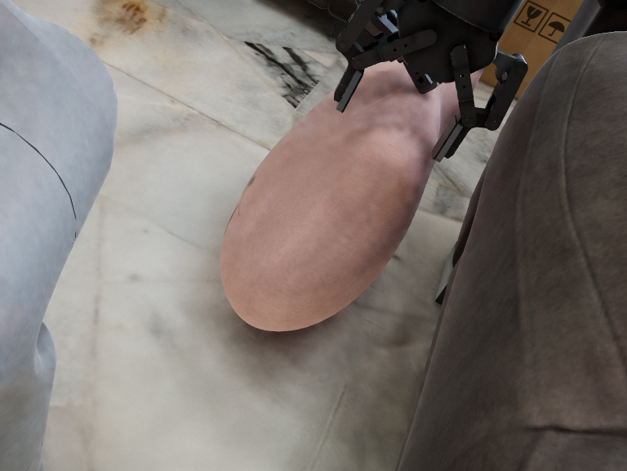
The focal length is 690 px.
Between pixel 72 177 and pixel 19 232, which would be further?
pixel 72 177

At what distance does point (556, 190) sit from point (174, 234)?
0.535 m

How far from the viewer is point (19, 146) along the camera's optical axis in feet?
0.953

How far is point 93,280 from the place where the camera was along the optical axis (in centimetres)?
76.6

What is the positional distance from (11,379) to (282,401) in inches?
18.25

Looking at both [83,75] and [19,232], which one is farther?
[83,75]

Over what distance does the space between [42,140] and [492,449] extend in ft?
0.787

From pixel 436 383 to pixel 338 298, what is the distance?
0.251 m

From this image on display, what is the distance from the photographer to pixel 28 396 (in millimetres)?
357

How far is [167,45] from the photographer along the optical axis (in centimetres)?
120.3

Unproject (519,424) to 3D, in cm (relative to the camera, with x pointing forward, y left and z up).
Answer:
(30.1, -9.1, -8.3)

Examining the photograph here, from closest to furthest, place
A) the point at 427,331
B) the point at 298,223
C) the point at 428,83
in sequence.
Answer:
1. the point at 298,223
2. the point at 428,83
3. the point at 427,331

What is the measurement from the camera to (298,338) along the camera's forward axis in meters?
0.807

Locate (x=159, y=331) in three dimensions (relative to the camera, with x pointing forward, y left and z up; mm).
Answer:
(746, 168, -104)

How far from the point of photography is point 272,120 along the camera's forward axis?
1.140 metres

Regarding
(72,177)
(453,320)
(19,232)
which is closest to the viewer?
(19,232)

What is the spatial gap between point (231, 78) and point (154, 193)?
368 mm

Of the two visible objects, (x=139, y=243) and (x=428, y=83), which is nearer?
(x=428, y=83)

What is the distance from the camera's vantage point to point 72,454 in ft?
2.014

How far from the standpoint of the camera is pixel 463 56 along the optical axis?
52.4 cm

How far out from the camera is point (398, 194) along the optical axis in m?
0.591

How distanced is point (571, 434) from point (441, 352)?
179 mm

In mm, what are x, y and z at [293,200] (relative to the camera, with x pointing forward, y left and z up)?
(635, 19, 32)
